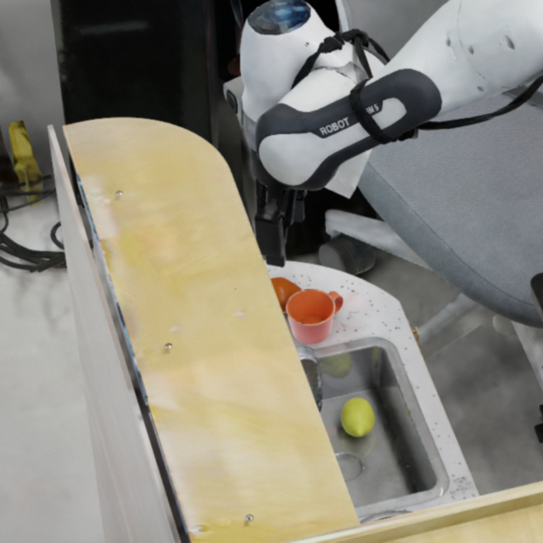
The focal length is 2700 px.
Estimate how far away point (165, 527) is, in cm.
249.4
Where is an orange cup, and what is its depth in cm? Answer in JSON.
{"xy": [300, 307], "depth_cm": 317.2}
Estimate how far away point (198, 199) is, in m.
2.729
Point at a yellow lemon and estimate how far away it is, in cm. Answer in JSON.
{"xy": [364, 419], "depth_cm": 312.2}
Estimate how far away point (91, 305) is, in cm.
275.8
